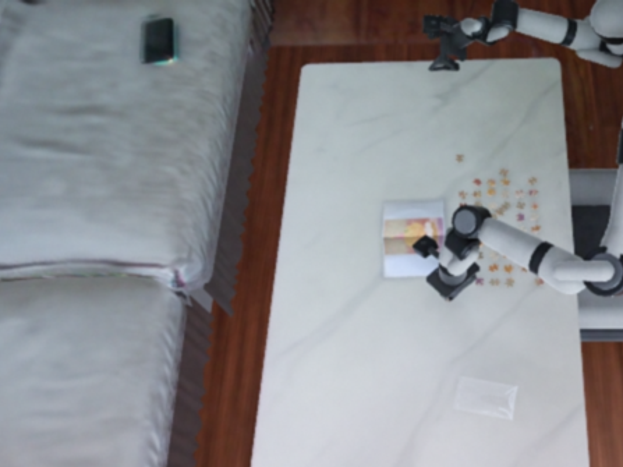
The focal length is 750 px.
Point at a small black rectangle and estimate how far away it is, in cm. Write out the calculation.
Pixel: (149, 52)
Edge pixels: (139, 41), (174, 41)
Size in pixels = 174 − 139 = 35 px
True size ≈ 10.2 cm
Distance from the camera = focal length × true size / size in pixels = 750 × 10.2 / 35 = 218.6 cm
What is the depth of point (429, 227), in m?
1.793
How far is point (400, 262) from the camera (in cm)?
175.4
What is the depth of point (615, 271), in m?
1.281
